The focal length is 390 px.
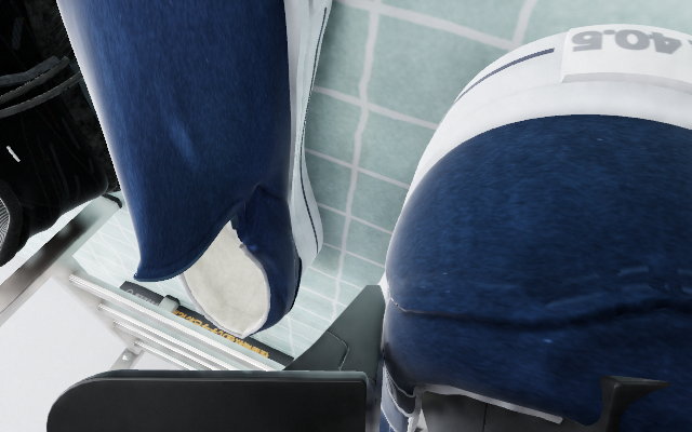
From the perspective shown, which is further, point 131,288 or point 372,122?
point 131,288

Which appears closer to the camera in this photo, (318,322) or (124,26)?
(124,26)

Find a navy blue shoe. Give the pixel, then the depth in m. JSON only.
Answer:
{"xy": [191, 131], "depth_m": 0.120}

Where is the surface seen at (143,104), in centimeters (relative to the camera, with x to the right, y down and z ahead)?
(-5.8, -3.2, 11.4)

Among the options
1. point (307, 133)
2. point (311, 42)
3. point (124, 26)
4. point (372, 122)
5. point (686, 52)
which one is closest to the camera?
point (686, 52)

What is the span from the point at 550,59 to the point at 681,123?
2.2 centimetres

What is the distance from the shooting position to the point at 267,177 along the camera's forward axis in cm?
15.0

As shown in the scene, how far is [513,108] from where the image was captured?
0.220 ft

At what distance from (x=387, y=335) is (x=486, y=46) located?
0.350ft

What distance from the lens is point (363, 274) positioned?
27.3 centimetres

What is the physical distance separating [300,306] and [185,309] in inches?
9.52

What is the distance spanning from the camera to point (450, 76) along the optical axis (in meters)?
0.14

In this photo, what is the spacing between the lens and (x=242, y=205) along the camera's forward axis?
153 millimetres

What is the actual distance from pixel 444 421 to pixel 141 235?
111 mm

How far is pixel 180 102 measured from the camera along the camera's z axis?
0.11 metres

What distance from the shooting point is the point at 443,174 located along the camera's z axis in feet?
0.23

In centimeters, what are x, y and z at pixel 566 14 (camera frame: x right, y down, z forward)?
(6.5, -5.9, 11.6)

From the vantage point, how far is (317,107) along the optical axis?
0.586ft
